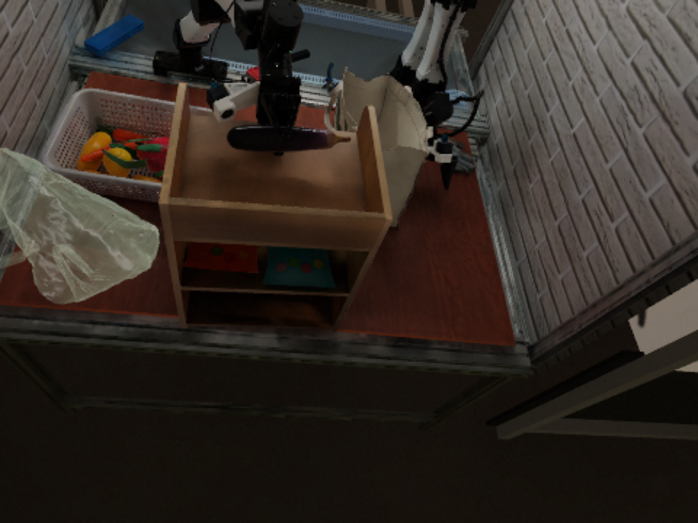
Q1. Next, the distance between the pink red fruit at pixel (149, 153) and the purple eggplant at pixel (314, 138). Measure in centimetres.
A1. approximately 48.7 centimetres

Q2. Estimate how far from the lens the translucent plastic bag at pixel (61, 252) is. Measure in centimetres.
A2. approximately 85.2 centimetres

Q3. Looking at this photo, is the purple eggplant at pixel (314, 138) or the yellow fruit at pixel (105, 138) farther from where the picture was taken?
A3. the yellow fruit

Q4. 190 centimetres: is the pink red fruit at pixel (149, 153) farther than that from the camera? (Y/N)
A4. N

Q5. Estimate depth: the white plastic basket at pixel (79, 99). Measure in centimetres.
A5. approximately 106.7 centimetres

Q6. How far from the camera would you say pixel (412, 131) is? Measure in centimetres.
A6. approximately 112.3 centimetres

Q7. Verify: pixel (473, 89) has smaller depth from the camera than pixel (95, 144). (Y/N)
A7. N

